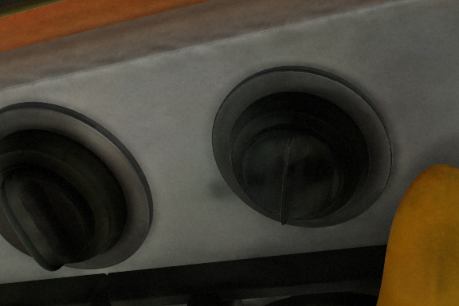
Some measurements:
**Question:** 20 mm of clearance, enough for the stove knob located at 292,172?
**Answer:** Nope

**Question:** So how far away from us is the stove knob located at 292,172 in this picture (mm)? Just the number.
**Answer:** 206

